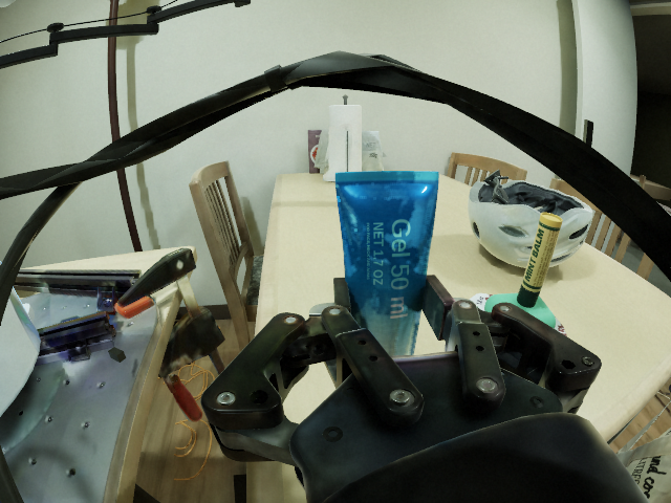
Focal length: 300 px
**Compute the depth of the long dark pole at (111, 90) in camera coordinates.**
roughly 0.802 m

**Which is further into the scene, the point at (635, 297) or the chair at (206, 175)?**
the chair at (206, 175)

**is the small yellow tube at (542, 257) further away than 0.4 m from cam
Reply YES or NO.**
NO

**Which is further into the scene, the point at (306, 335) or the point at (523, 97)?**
the point at (523, 97)

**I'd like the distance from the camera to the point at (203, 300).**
roughly 1.488 m

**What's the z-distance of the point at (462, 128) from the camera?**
roughly 1.323 m

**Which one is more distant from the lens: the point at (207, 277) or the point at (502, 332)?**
the point at (207, 277)

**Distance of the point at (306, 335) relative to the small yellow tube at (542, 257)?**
roughly 0.157 m

